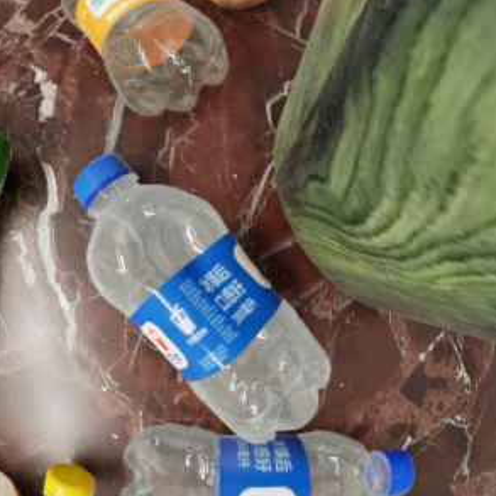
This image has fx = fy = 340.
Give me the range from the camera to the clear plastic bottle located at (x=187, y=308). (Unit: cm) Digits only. 12.6
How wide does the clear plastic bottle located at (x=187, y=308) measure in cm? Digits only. 5.7
